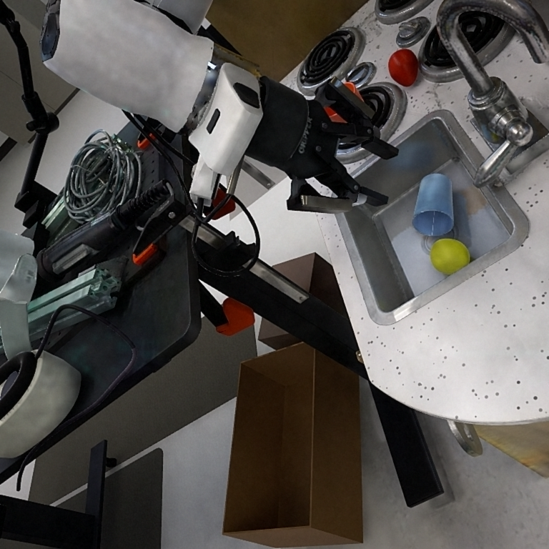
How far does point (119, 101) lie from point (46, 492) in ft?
6.272

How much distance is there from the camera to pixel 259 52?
38.30 inches

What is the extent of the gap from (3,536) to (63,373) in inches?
40.77

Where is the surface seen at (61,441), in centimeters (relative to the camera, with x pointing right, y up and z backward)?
(-80.4, -63.1, -208.8)

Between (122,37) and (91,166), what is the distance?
0.503m

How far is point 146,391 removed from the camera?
1.865 m

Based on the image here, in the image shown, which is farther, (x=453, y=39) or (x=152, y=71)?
(x=453, y=39)

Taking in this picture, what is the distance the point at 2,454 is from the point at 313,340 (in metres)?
0.544

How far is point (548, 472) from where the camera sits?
0.917m

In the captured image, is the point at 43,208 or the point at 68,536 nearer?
the point at 43,208

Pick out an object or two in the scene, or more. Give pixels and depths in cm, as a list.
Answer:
- faucet [451, 40]: 49.5 cm
- red toy tomato [400, 68]: 73.4 cm
- grey cable [116, 174]: 83.4 cm
- blue cup [432, 187]: 67.1 cm
- tap lever [515, 130]: 52.4 cm

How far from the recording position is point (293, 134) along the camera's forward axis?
0.504 m

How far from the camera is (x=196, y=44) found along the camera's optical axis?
0.464 meters

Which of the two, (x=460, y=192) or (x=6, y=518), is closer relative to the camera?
(x=460, y=192)

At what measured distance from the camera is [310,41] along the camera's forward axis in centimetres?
97.3

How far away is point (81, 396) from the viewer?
66.7cm

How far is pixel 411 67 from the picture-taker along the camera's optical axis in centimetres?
73.1

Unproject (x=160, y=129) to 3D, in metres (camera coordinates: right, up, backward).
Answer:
(-0.188, 0.239, -0.909)
